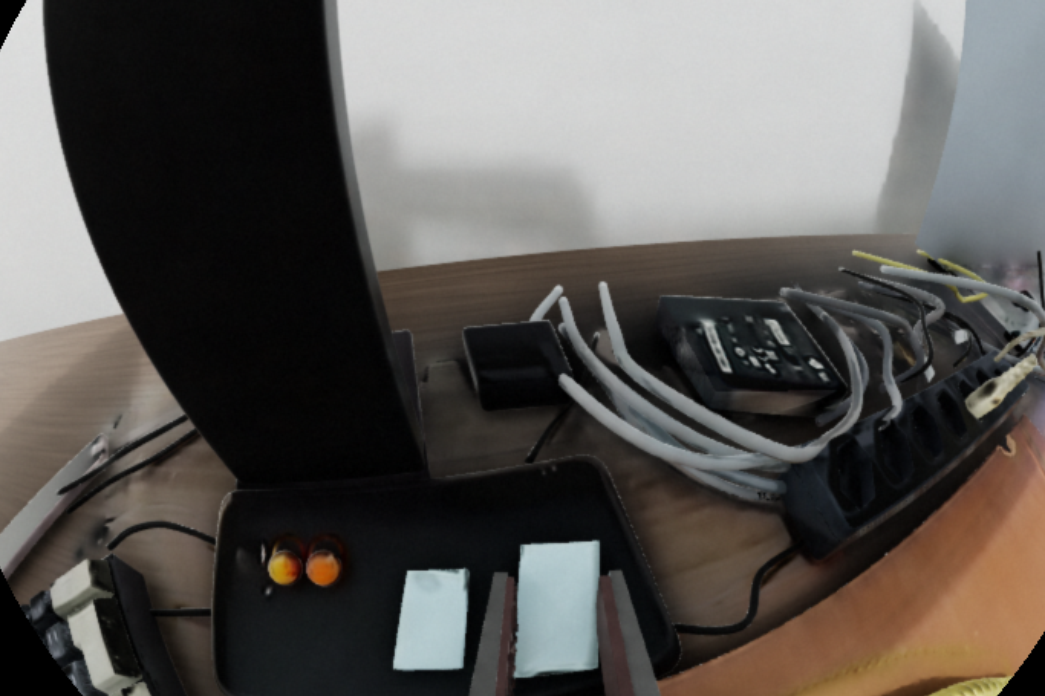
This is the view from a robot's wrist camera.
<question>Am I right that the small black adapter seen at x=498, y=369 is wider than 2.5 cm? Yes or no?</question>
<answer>Yes</answer>
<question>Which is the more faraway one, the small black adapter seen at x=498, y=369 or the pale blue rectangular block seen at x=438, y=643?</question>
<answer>Farther: the small black adapter</answer>
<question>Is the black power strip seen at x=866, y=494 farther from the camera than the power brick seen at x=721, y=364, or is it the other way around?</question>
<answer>That would be the power brick.</answer>
